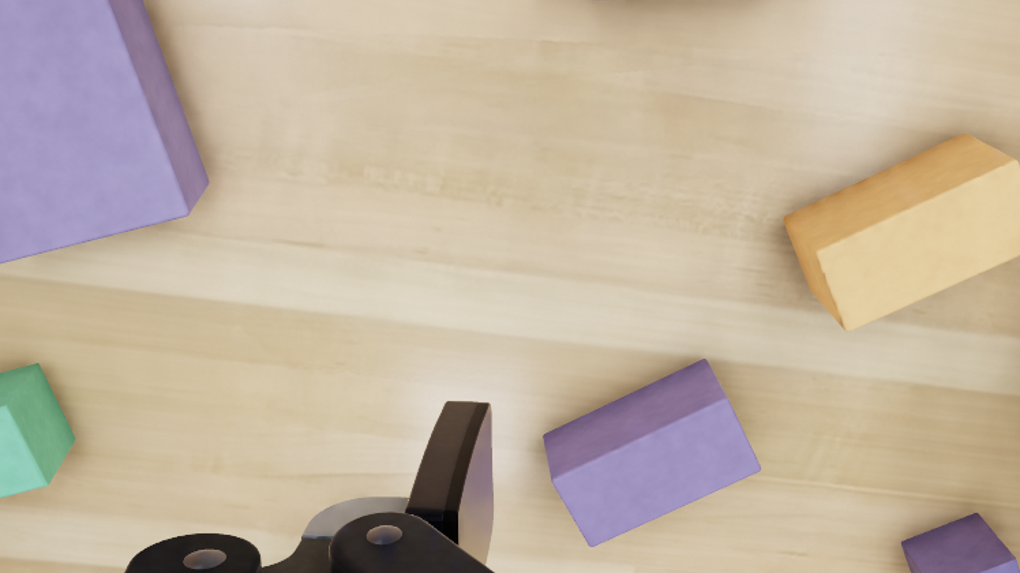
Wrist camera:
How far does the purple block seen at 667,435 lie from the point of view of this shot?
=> It's roughly 40.7 cm from the lens.
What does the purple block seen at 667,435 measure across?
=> Maybe 5.0 cm.
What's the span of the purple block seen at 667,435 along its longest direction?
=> Around 7.4 cm, longest side.
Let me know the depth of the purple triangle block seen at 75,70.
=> The depth is 33.8 cm.
